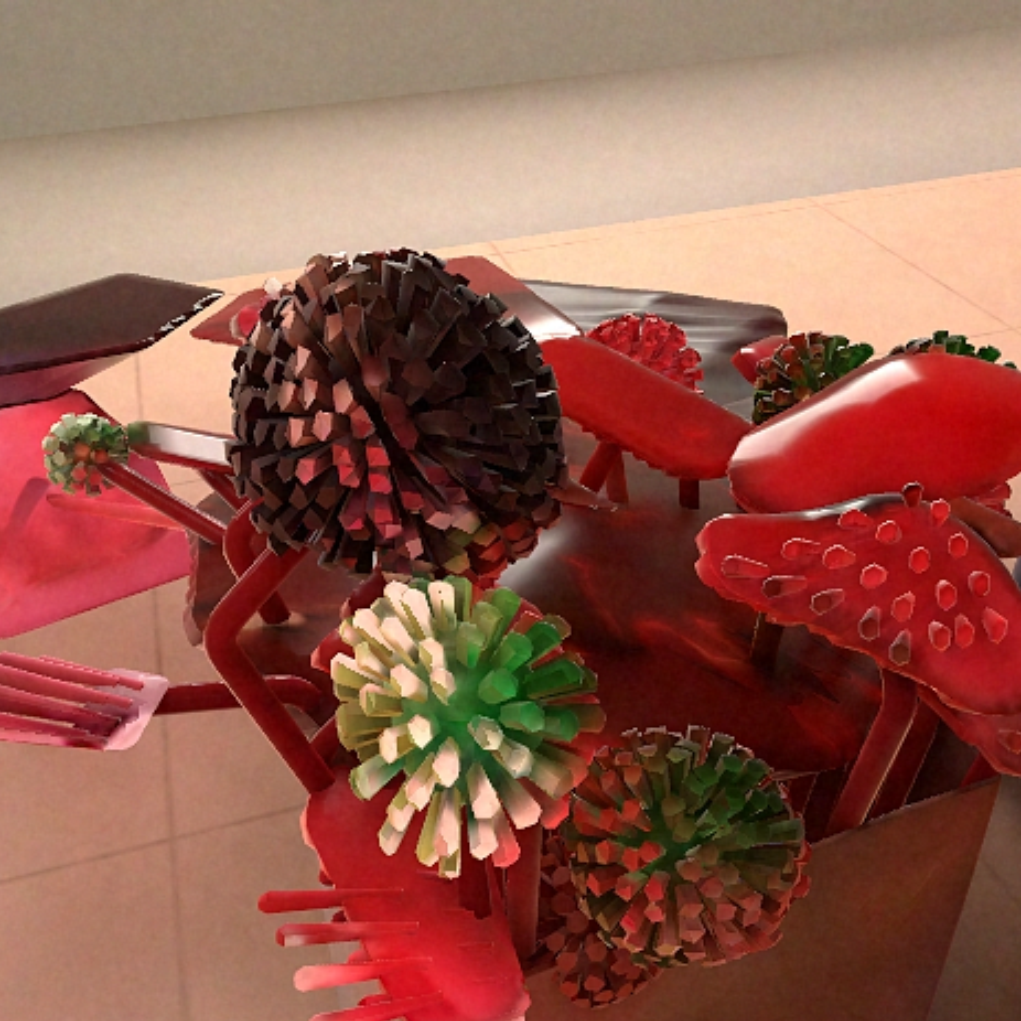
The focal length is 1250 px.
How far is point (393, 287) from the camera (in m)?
0.410
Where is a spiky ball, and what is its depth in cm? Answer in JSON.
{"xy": [656, 817], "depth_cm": 45.4}
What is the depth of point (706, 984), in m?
0.546
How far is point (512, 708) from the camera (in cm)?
39.1
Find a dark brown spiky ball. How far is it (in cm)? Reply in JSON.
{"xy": [417, 400], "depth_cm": 40.7}
